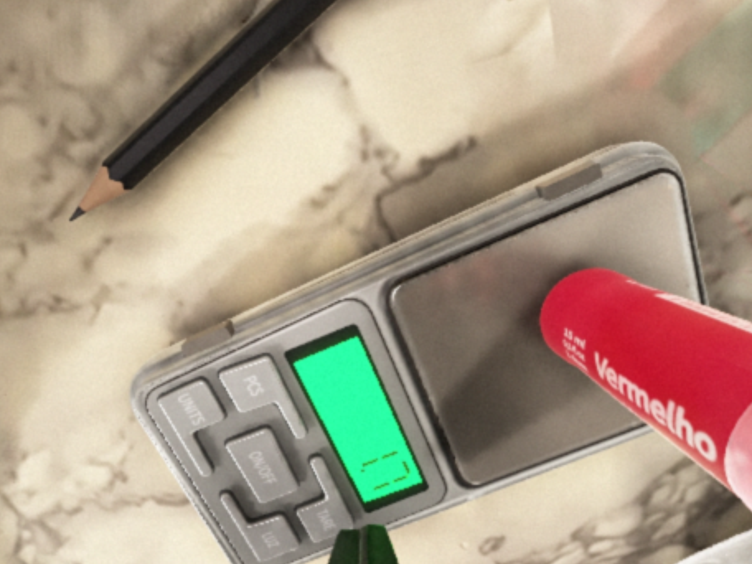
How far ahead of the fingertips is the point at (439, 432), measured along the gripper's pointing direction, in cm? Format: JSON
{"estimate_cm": 1.5}
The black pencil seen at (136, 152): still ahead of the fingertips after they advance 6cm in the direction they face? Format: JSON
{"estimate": false}
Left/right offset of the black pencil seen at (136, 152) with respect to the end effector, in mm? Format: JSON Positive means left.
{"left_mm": 43}
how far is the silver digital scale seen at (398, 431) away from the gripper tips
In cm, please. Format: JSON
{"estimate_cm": 2.4}
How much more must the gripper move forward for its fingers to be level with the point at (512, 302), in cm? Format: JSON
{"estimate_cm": 1.9}
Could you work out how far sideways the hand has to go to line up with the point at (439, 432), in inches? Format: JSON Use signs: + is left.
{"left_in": -0.7}
